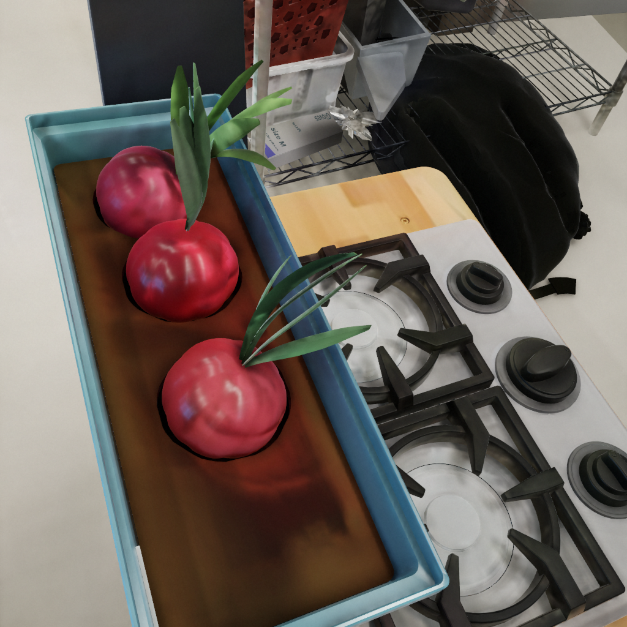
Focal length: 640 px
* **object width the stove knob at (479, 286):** 1.4in
